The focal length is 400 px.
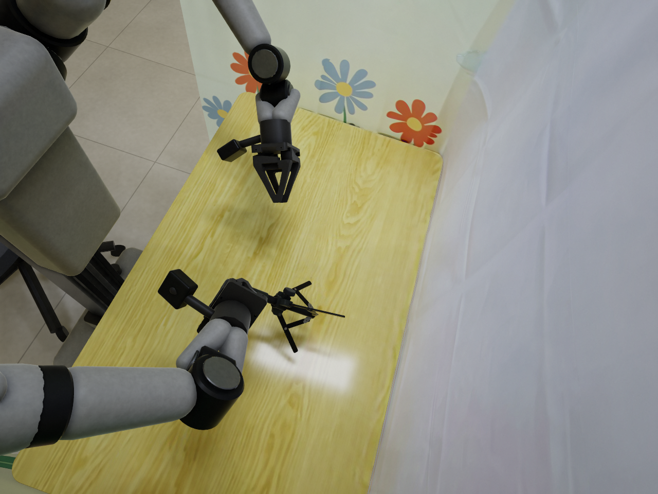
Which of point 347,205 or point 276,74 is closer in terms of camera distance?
point 276,74

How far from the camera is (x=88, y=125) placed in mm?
1944

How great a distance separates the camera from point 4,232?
2.071 ft

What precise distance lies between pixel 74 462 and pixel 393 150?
991 millimetres

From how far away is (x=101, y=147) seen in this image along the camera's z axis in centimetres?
189.6

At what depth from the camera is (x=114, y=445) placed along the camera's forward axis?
2.384 feet

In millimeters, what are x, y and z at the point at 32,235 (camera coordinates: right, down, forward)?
(-459, -18, 625)

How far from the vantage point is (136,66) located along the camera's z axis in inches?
84.87

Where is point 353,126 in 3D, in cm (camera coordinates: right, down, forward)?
(7.1, -34.1, 114.7)

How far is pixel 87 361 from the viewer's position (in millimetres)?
785

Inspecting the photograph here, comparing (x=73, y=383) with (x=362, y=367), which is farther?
(x=362, y=367)

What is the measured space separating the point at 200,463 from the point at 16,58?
677mm

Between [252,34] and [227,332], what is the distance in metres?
0.49

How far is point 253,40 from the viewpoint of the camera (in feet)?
2.25

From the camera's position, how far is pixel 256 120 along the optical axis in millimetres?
1115

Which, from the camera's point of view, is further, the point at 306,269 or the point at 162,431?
the point at 306,269

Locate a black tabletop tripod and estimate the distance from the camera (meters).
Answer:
[277,303], 0.720 meters

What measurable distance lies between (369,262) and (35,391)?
0.72 meters
